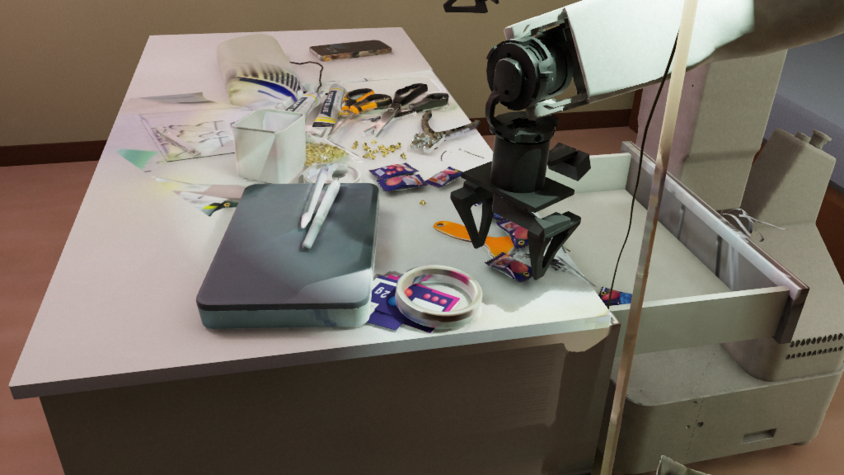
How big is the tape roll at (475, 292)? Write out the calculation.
True size ~ 9.0 cm
Edges: (395, 291), (481, 302)
Size in the image = sqrt((481 - 395)**2 + (302 - 291)**2) = 87 px
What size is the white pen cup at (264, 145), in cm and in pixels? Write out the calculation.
True size ~ 10.3 cm
Edges: (234, 145), (305, 145)
Size in the image = 305 - 234 = 71 px
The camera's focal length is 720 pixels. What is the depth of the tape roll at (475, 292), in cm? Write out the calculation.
Distance = focal length * true size / size in the image = 720 * 9.0 / 87 = 74.5 cm
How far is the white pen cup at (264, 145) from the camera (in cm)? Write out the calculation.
Distance = focal length * true size / size in the image = 720 * 10.3 / 71 = 104.5 cm
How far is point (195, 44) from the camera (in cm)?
161.2
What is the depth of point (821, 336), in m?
1.392
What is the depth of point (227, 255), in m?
0.790
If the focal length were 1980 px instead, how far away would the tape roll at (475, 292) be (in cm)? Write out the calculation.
Distance = focal length * true size / size in the image = 1980 * 9.0 / 87 = 204.8 cm
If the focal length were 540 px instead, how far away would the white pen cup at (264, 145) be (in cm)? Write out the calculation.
Distance = focal length * true size / size in the image = 540 * 10.3 / 71 = 78.3 cm
